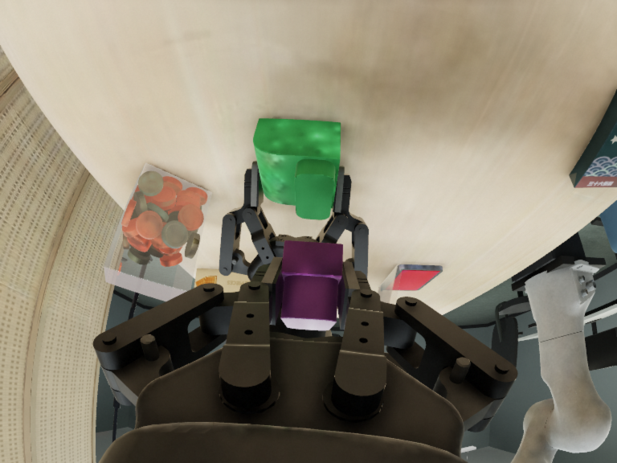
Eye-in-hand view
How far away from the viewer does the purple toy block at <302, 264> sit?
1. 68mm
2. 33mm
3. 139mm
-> 3.
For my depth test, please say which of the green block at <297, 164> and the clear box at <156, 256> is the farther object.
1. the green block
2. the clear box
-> 2.
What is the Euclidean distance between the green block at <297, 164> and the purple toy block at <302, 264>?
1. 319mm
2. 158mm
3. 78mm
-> 3.
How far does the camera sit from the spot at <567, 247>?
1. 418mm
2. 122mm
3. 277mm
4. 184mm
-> 1.
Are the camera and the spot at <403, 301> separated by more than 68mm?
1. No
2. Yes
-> 2.
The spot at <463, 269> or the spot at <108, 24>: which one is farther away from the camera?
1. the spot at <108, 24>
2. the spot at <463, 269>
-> 2.
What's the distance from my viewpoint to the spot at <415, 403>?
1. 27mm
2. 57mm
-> 2.
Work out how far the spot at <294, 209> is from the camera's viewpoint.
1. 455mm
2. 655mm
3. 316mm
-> 3.
